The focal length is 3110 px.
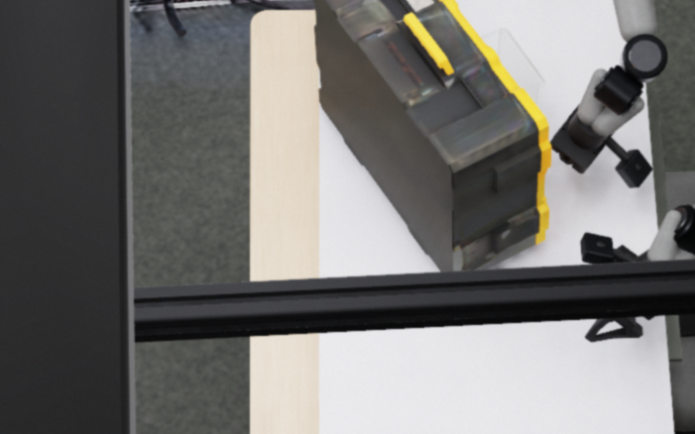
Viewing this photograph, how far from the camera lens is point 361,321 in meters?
2.929

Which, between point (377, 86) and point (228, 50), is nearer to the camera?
point (377, 86)

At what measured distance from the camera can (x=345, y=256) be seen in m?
4.554

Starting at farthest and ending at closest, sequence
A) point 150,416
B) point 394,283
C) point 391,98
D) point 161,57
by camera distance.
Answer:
1. point 161,57
2. point 150,416
3. point 391,98
4. point 394,283

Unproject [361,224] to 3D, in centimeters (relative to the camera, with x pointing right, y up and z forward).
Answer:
(2.0, -1.1, 458.4)

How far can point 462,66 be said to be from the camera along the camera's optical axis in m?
4.351

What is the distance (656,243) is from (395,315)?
1463 mm

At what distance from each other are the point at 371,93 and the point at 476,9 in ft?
1.413

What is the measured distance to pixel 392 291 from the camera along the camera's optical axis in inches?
115.12

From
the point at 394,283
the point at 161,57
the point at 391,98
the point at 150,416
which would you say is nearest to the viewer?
the point at 394,283

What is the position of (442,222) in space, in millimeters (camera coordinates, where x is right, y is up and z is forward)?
(135, -8, 4402)

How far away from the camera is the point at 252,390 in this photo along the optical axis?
14.612ft

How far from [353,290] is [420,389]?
150.9cm

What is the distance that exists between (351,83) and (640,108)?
16.52 inches

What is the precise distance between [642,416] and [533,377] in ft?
0.546

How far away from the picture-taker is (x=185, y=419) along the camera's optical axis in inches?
200.63

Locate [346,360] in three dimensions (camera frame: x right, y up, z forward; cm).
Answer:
(-0.1, -20.5, 445.2)

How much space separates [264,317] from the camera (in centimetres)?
290.9

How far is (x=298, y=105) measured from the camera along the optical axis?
473.7cm

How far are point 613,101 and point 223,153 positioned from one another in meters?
1.144

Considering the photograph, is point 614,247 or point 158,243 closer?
point 614,247

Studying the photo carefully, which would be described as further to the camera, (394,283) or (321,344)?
(321,344)

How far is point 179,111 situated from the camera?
17.881ft
